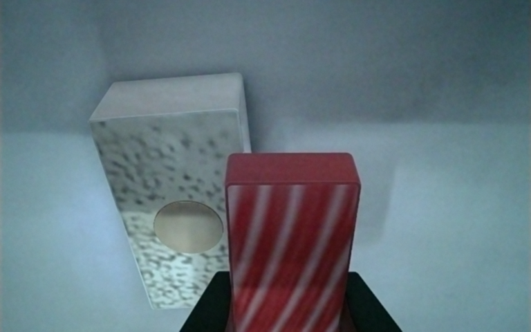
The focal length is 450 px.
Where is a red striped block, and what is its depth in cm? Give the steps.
Position in the image: (281, 221)
Edge pixels: (227, 242), (353, 242)
Span in pixels = 353 − 227 = 126 px
True span ≈ 2.5 cm
Distance = focal length × true span ÷ span in pixels = 450 × 2.5 ÷ 126 = 8.9 cm
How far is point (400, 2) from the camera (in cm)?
11.4
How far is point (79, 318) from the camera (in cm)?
18.4
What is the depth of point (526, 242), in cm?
16.1
